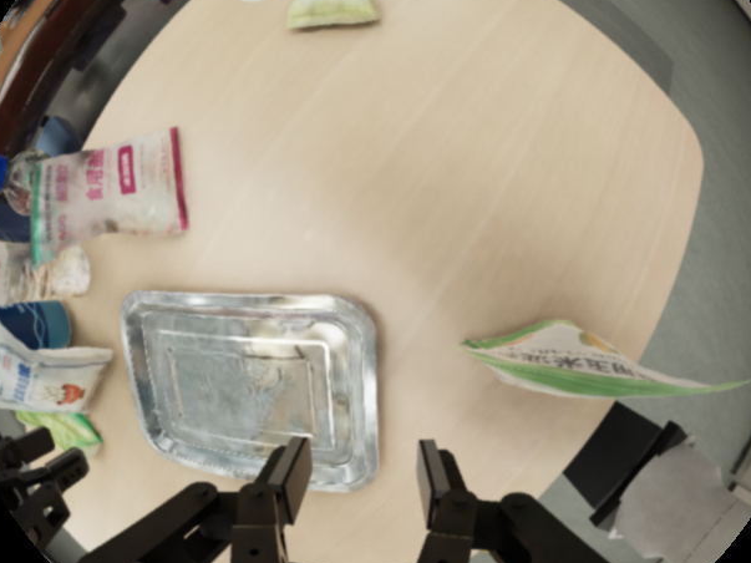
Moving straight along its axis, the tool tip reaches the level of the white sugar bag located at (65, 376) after 6.4 cm.
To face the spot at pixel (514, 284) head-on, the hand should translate 12.0 cm to the right and 6.7 cm up.
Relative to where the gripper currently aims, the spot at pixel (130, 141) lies 21.3 cm to the left and 19.1 cm up.
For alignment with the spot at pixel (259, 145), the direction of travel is left.
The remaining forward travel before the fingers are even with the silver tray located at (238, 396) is 12.8 cm.
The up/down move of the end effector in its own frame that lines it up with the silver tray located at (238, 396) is 3.7 cm down.
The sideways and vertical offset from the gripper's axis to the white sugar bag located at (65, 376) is 31.2 cm to the left and 3.1 cm down.
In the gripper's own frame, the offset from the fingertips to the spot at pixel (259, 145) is 9.9 cm to the left, 18.8 cm up and 13.0 cm forward.
